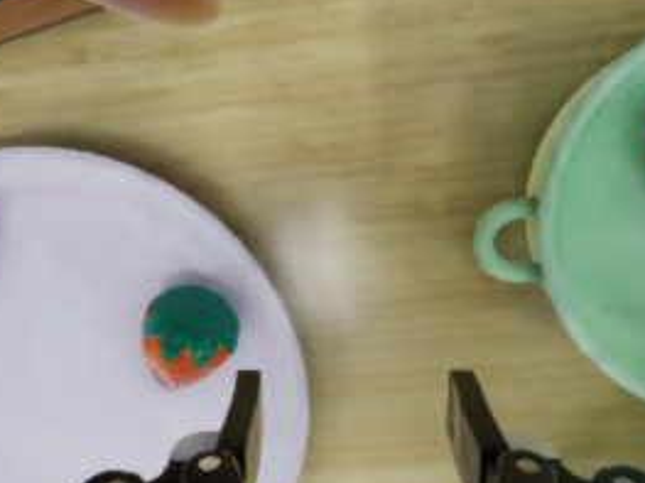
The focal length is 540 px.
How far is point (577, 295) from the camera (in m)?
0.250
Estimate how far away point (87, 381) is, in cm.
28.3
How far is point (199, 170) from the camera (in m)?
0.265
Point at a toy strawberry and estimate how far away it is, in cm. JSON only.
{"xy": [172, 346], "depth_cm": 23.0}
